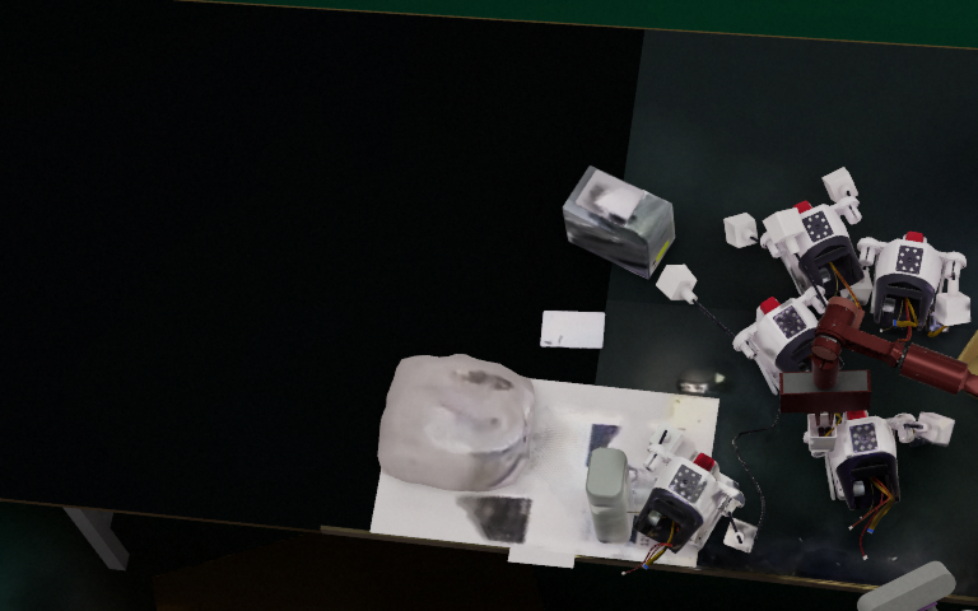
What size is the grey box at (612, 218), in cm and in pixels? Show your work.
Actual size ≈ 23.7 cm
Opposite edges: (568, 197), (669, 246)
Size in the image = √((669 − 568)² + (246 − 197)²) = 112 px
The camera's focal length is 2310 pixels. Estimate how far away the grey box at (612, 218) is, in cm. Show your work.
Depth = focal length × actual size ÷ size in the image = 2310 × 23.7 ÷ 112 = 488.8 cm
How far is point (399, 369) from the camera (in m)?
4.67
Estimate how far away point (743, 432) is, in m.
4.50
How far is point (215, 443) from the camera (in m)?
4.65
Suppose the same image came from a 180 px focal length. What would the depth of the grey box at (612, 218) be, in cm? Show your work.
Depth = focal length × actual size ÷ size in the image = 180 × 23.7 ÷ 112 = 38.1 cm
